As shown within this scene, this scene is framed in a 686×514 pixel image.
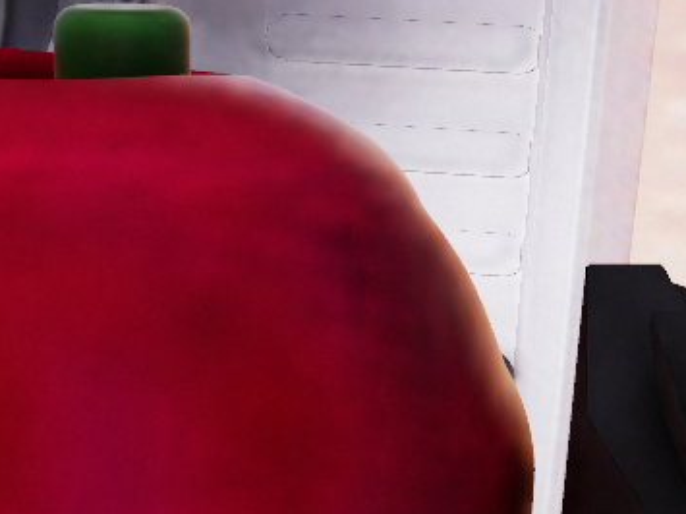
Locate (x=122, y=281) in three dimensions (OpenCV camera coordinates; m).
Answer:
(-0.008, 0.001, 0.057)

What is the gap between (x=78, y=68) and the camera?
6.9 cm

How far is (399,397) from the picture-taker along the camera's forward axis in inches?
2.44

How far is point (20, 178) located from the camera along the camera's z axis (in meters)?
0.057

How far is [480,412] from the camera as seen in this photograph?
6.7cm

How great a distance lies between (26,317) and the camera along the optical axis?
5.7cm

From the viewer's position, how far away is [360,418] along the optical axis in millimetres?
60

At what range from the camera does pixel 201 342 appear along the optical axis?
0.189ft

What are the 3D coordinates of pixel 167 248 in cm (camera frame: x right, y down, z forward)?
(-0.6, 0.0, 5.7)

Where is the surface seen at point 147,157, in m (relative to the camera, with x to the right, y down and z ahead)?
(-0.007, -0.004, 0.058)

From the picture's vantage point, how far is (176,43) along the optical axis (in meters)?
0.069

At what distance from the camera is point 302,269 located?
0.195 feet
